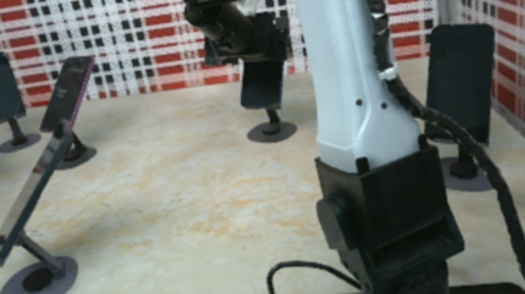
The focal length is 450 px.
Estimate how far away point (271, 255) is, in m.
0.491
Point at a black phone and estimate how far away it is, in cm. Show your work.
Location: (256, 85)
Edges: (242, 83), (282, 86)
Size in the image = √((282 − 242)² + (86 − 83)²) = 40 px
Real size ≈ 7.1 cm
Distance = focal length × real size ÷ size in the image = 450 × 7.1 ÷ 40 = 79.9 cm
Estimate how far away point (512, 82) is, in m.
0.798
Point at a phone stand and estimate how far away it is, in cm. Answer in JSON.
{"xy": [48, 287], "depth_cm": 49.6}
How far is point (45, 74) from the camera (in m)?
1.194
